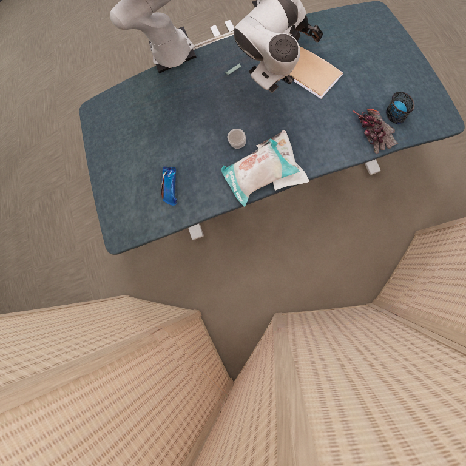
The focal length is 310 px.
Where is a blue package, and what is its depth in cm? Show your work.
Location: (170, 191)
Edge pixels: (168, 166), (169, 204)
Size in pixels = sqrt((169 - 168)^2 + (204 - 166)^2) = 38 px
Real size: about 14.0 cm
Depth = focal length * real size / size in pixels = 310 * 14.0 / 38 = 114.2 cm
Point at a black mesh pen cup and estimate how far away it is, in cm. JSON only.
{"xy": [388, 111], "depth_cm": 99.3}
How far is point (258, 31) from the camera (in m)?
0.620
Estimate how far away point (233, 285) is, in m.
1.775
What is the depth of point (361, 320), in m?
1.219
